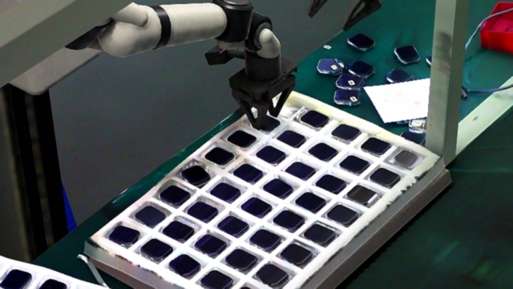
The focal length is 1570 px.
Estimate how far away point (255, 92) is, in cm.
247.8
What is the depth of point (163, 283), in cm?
229.9
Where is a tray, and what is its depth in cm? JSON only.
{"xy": [403, 213], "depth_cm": 243.8}
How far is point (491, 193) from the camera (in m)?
2.510
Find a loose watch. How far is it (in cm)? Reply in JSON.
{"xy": [361, 68], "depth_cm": 277.0}
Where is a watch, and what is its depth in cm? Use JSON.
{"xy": [340, 135], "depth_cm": 255.5}
